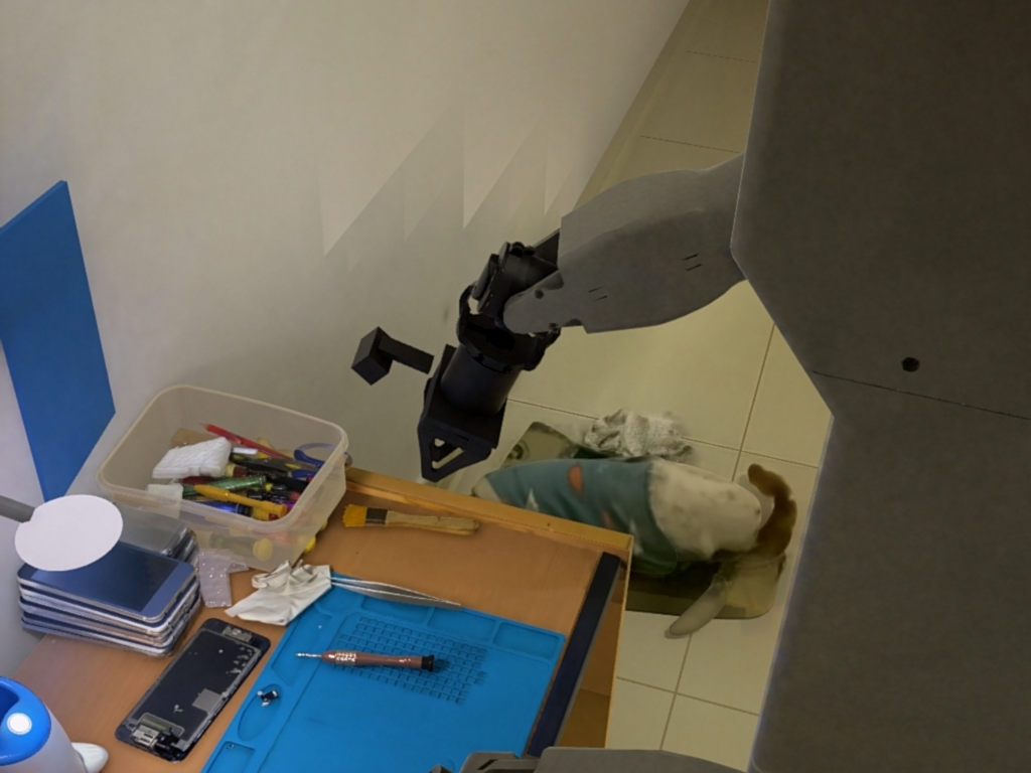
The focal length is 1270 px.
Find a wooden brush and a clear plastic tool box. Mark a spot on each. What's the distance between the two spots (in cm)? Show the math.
Wooden brush: at (369, 512), depth ≈ 118.9 cm
Clear plastic tool box: at (282, 426), depth ≈ 119.9 cm
Difference across the image ≈ 11.6 cm
Depth difference = 119.9 - 118.9 = 1.0 cm
Straight-line distance = sqrt(difference across the image^2 + depth difference^2) = sqrt(11.6^2 + 1.0^2) = 11.6 cm
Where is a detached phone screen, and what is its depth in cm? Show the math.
Location: (199, 692)
Edge pixels: (144, 751), (243, 628)
Size in the image = sqrt((243 - 144)^2 + (751 - 628)^2) = 158 px
True size ≈ 13.4 cm
Depth = focal length * true size / size in the image = 1270 * 13.4 / 158 = 107.7 cm
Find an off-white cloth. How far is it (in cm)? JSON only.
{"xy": [313, 581], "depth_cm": 111.5}
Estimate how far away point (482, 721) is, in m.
1.013
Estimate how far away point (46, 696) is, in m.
1.022
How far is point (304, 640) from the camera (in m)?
1.074
